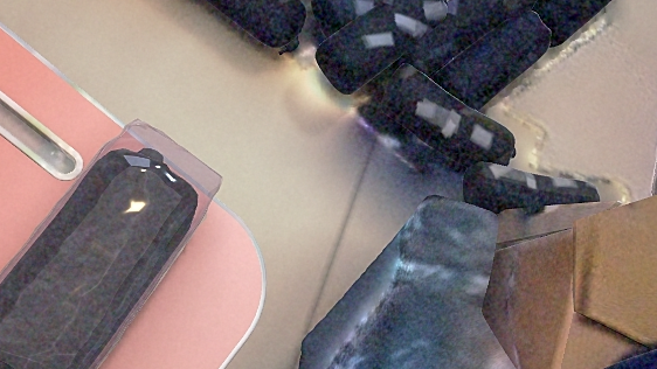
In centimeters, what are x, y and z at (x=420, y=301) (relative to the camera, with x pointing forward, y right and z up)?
(68.7, 7.9, -10.2)

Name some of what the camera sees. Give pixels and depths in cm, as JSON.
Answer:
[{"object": "sleeved dark pouch", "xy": [131, 211], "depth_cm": 47.6}]

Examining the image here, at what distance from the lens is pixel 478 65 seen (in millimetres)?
880

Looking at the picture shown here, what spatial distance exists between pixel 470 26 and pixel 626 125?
0.835 feet

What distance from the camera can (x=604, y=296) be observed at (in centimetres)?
65.9

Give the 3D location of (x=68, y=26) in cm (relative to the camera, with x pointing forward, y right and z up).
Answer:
(81.0, -26.0, 15.8)

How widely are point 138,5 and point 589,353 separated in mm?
555

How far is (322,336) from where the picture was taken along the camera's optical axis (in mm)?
671

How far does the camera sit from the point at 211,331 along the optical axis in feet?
1.740

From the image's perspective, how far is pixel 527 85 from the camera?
0.958 meters

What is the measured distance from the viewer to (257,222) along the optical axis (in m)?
0.823

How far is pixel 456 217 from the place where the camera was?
2.439 feet

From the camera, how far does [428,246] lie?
2.359 feet

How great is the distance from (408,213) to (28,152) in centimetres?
45.6
